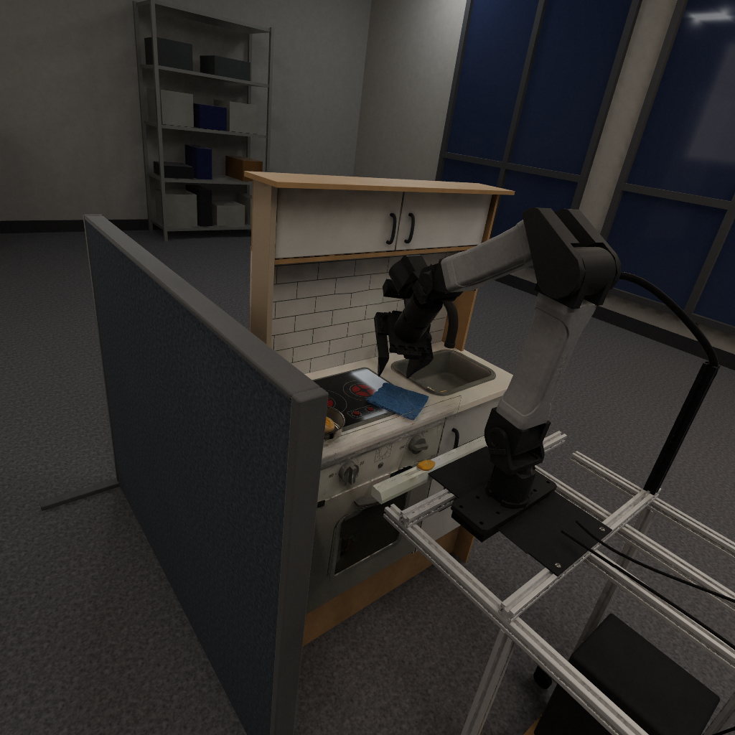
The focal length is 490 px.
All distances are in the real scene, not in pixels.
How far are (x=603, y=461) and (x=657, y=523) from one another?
36.2 centimetres

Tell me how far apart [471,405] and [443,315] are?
342 millimetres

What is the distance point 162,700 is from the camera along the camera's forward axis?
107.0 cm

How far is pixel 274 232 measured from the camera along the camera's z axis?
853 mm

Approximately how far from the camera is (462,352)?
1366 mm

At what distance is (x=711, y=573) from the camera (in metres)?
1.615

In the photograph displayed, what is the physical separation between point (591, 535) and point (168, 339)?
78.4 centimetres

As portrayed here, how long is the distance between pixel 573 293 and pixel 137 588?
1.301m

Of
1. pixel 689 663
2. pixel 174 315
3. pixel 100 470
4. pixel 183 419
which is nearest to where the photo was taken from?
pixel 174 315

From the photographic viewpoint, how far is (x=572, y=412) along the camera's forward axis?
8.166ft

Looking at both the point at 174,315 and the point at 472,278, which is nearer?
the point at 472,278

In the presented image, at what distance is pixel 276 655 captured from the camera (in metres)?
0.793

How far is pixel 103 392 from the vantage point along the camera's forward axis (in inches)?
83.26

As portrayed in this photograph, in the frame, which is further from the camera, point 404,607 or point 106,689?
point 404,607

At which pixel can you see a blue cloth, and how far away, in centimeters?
(404,400), 105.9 centimeters

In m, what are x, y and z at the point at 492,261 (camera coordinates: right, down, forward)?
(0.182, -0.155, 0.718)

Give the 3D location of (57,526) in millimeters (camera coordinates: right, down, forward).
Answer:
(-917, 469, 1453)

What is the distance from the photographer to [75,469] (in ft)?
5.496
